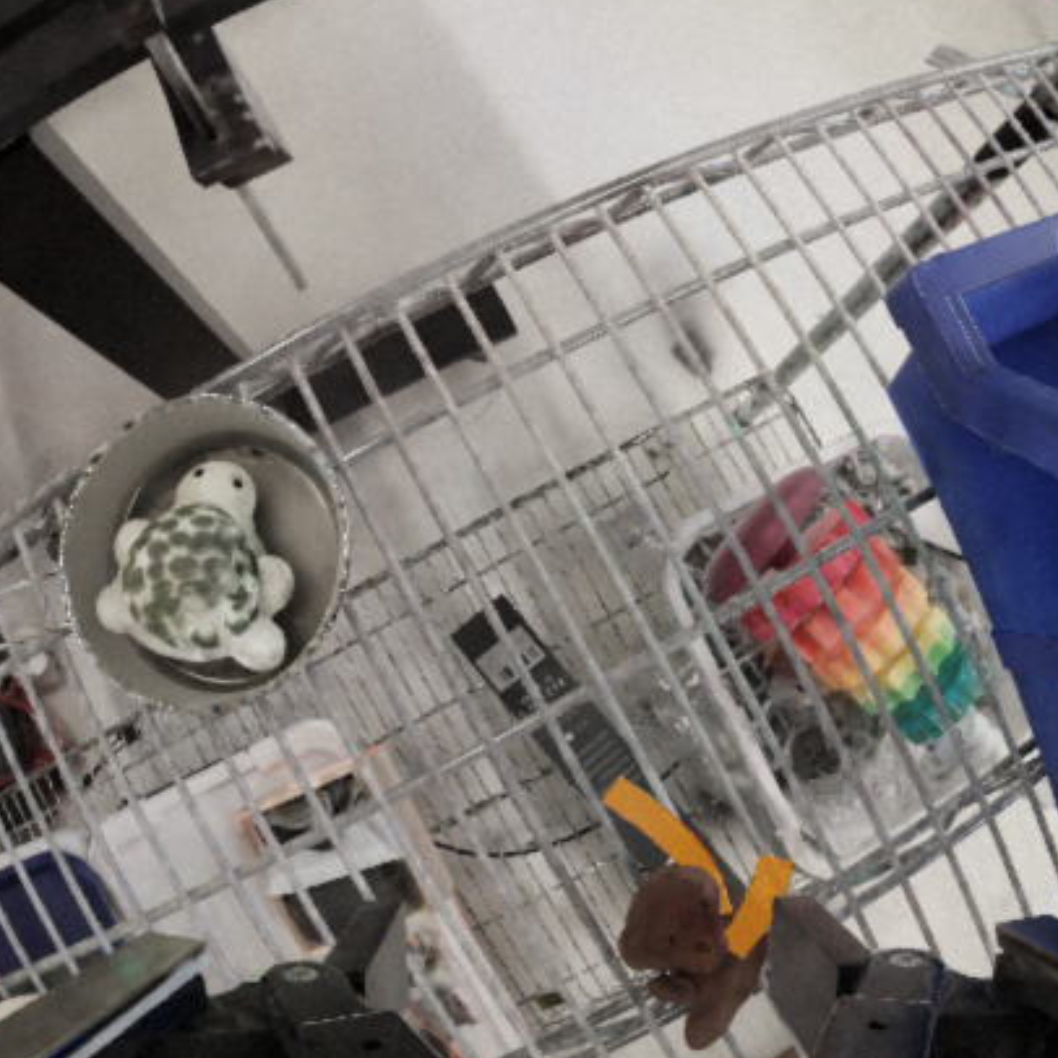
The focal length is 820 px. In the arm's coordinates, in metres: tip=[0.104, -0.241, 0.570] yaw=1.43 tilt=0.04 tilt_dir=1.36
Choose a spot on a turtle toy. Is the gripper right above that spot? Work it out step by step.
Turtle toy: at (233, 587)
Spot straight below the gripper: (531, 705)
Offset right in the image ≈ -0.094 m
Offset up in the image ≈ 0.074 m
Image right, in the arm's axes = (cos(yaw), sin(yaw)) = (cos(1.43), sin(1.43)) = (0.140, 0.990)
Image up, in the arm's axes = (-sin(yaw), cos(yaw)) = (-0.990, 0.140)
Move = offset right * image right + offset up * image up = -0.094 * (0.140, 0.990) + 0.074 * (-0.990, 0.140) = (-0.086, -0.083) m
Goal = tip + move = (0.104, -0.241) + (-0.086, -0.083) = (0.018, -0.324) m
Distance to move = sqrt((-0.086)^2 + (-0.083)^2) = 0.120 m
Lined up (within 0.02 m)? 0.120 >= 0.02, so no
